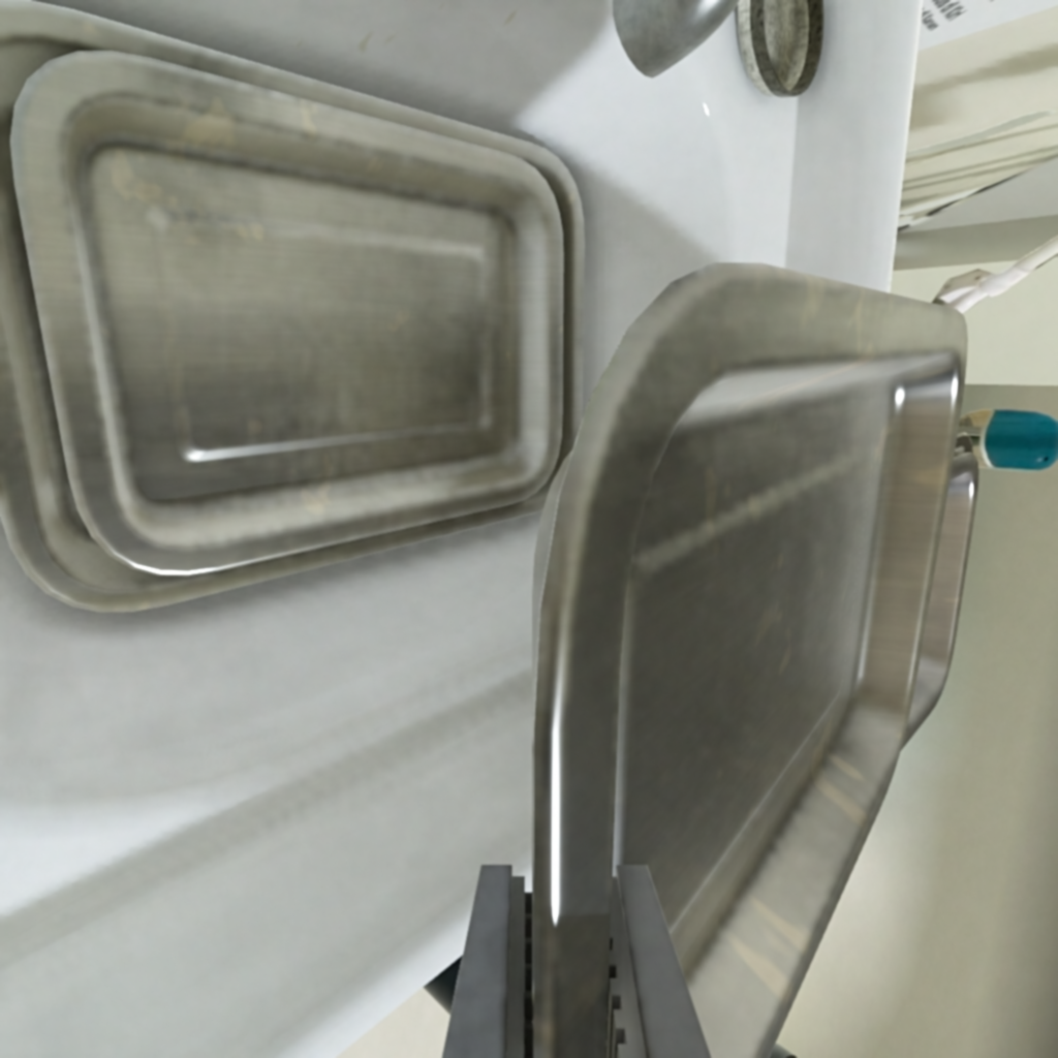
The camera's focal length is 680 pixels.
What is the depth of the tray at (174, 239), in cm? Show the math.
True span ≈ 18.7 cm
Edges: (266, 88), (349, 541)
Span in pixels = √((349 − 266)² + (541 − 88)²) = 461 px
Distance from the camera = focal length × true span ÷ span in pixels = 680 × 18.7 ÷ 461 = 27.6 cm
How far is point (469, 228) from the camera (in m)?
0.367
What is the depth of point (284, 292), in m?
0.300
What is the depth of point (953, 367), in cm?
23.6
